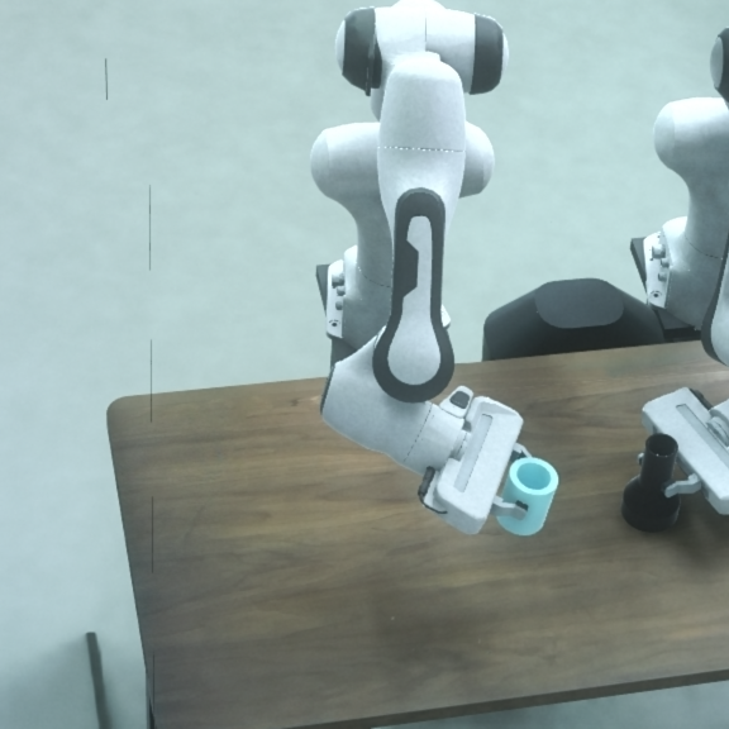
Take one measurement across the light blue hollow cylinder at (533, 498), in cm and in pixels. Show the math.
Real size ~ 6.3 cm
Opposite edges: (503, 488), (550, 504)
Apparent size = sqrt((550 - 503)**2 + (504 - 488)**2) = 50 px
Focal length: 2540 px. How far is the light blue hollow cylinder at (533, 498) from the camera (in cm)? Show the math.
Depth = focal length * real size / apparent size = 2540 * 6.3 / 50 = 320.0 cm
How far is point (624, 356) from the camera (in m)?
3.690
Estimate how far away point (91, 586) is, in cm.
421.1
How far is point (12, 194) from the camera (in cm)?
482.9
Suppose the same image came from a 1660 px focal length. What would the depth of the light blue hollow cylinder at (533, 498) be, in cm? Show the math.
Depth = focal length * real size / apparent size = 1660 * 6.3 / 50 = 209.2 cm
